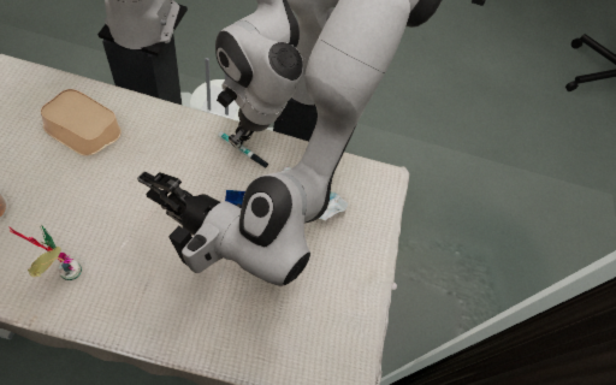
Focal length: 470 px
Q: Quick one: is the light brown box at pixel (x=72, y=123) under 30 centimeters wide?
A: yes
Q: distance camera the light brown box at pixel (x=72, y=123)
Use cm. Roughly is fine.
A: 108 centimeters or so.
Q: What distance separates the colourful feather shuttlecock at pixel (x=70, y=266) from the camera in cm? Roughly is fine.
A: Around 94 centimeters.
